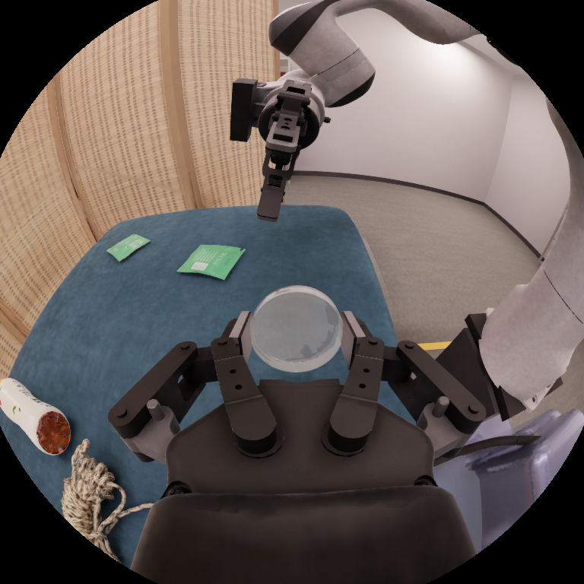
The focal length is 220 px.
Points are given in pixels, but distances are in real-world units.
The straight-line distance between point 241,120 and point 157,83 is fifty-two centimetres.
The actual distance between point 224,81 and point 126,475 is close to ninety-seven centimetres.
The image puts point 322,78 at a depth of twenty-one centimetres.
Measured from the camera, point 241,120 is twenty-two centimetres away.
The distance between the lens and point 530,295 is fifteen centimetres.
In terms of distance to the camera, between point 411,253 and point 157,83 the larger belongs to point 411,253.
